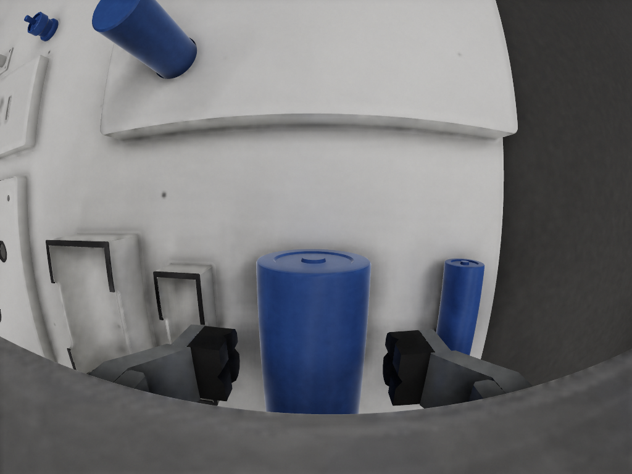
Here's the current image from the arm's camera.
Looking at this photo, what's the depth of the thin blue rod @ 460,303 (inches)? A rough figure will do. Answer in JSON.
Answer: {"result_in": 3}
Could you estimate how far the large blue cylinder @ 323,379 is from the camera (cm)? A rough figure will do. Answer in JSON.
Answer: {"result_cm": 7}
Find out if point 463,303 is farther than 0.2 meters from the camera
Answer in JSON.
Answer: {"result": false}
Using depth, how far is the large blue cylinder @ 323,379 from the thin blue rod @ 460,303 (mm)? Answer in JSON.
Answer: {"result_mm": 51}
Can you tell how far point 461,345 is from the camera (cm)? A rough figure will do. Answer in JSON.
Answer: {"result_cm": 9}
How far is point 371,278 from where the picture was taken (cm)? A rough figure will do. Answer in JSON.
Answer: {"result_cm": 10}
